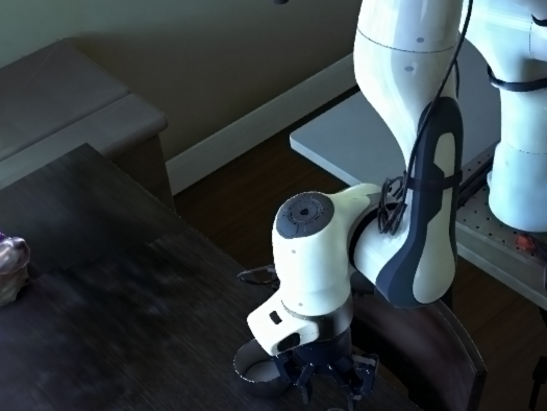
Question: What's the depth of the point at x=292, y=215 in this frame?
Answer: The estimated depth of the point at x=292, y=215 from the camera is 1.14 meters.

Question: The point at x=438, y=330 to the point at x=303, y=188, how far?
Answer: A string stretched from the point at x=438, y=330 to the point at x=303, y=188 would measure 1.63 meters.

Question: What depth would a depth sensor at the camera report for the point at x=180, y=88?
Answer: The distance between the camera and the point at x=180, y=88 comes out to 2.94 meters.

Question: What's the z-distance of the point at x=508, y=386 from the camera?
Answer: The distance from the camera to the point at x=508, y=386 is 2.40 meters.

Question: Please verify whether the lens is less than 0.7 meters from the point at x=438, y=330. Write 1 for yes and 0 for no.
Answer: 0

Question: Estimate how far from the lens the point at x=309, y=13 is.
Answer: The distance from the camera to the point at x=309, y=13 is 3.15 meters.

Question: I'd like to know which is nearer the camera: the point at x=514, y=110 or the point at x=303, y=188.
Answer: Measured from the camera, the closer of the point at x=514, y=110 and the point at x=303, y=188 is the point at x=514, y=110.

